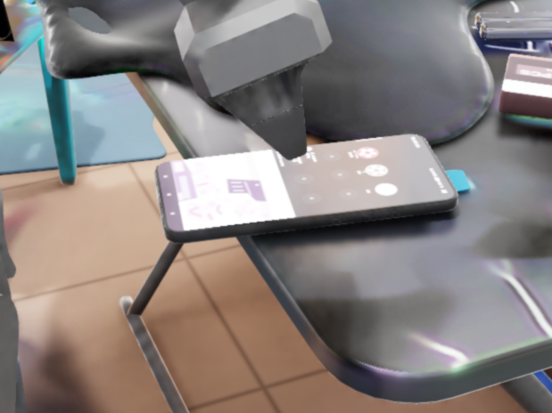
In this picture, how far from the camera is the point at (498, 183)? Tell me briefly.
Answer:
Looks like 60.6 cm.
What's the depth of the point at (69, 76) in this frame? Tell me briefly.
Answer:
Looks like 72.2 cm.
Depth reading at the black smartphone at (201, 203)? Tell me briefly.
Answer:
I'd estimate 57.0 cm.
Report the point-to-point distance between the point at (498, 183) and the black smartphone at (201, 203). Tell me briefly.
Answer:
About 17.2 cm apart.
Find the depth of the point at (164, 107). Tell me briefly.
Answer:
Maybe 67.8 cm.
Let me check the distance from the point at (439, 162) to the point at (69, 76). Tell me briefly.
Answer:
The distance is about 27.5 cm.
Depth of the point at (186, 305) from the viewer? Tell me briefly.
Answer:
About 151.1 cm from the camera.
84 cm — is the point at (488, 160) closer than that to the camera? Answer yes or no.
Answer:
yes
